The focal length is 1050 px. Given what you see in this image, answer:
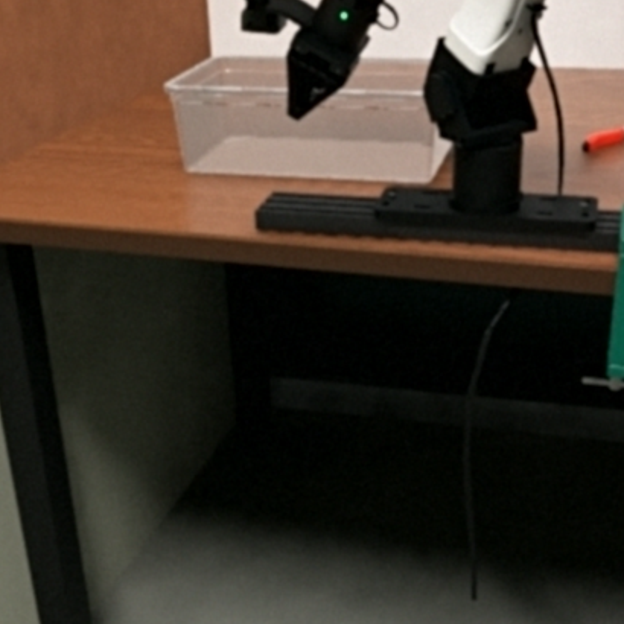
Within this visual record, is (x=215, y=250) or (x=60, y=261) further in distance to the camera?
(x=60, y=261)

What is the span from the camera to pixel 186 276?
72.61 inches

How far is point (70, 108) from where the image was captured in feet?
4.61

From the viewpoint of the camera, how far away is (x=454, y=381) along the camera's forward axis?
6.955 ft

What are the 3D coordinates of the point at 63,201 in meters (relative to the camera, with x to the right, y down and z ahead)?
(-0.266, -0.118, 1.124)

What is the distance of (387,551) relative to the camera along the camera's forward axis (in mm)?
1743

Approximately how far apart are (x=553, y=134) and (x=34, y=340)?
2.209 feet

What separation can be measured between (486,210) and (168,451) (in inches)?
40.97

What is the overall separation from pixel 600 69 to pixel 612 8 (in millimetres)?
90

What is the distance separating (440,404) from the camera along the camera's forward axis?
2104 mm

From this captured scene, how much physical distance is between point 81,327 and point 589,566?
89.3 centimetres

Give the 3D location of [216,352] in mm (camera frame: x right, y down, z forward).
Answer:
(-183, 78, 2014)

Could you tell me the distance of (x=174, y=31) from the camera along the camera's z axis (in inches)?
66.22

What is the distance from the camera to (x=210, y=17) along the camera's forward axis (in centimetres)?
180.6

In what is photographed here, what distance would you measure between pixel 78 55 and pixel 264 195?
0.45 m

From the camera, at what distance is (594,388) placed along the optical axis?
2.05m

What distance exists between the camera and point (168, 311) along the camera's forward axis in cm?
178.5

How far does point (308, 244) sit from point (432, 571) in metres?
0.88

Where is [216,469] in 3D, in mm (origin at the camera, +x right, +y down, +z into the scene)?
(-182, 301, 1992)
